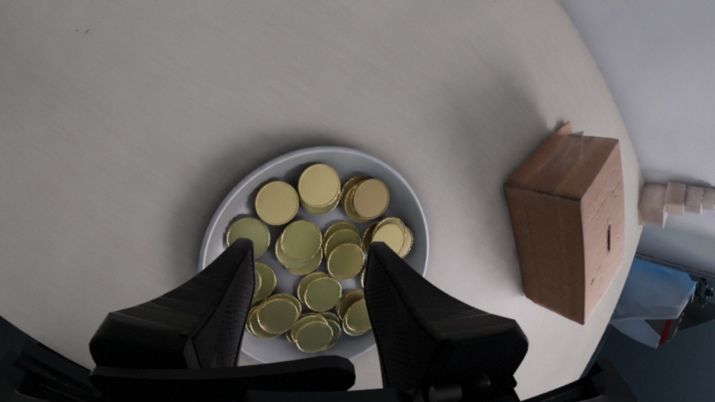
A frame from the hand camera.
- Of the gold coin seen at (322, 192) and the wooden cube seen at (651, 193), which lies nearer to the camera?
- the gold coin
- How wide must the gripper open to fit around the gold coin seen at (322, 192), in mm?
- Looks like 33 millimetres.
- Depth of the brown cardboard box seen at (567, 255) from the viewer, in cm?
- The camera is 27.0 centimetres from the brown cardboard box seen at (567, 255).
